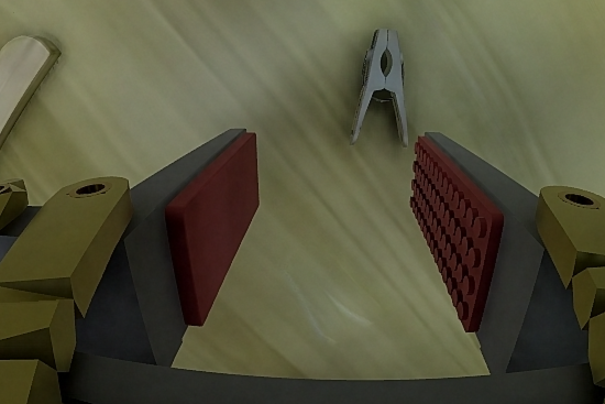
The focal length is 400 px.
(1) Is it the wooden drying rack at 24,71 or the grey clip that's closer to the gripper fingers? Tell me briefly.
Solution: The grey clip — that one's closer.
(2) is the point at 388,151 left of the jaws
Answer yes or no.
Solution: no
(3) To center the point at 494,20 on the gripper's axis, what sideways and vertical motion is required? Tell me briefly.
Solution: Move the gripper 78 millimetres right and 54 millimetres up.
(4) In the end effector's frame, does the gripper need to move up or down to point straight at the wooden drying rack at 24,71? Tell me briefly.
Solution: Move up.
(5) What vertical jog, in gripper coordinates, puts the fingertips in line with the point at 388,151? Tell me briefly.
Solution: Shift 15 millimetres down.
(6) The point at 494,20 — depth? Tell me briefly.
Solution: It's 167 millimetres away.
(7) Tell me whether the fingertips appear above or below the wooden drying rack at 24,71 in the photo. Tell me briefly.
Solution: In the photo, the fingertips are below the wooden drying rack at 24,71.
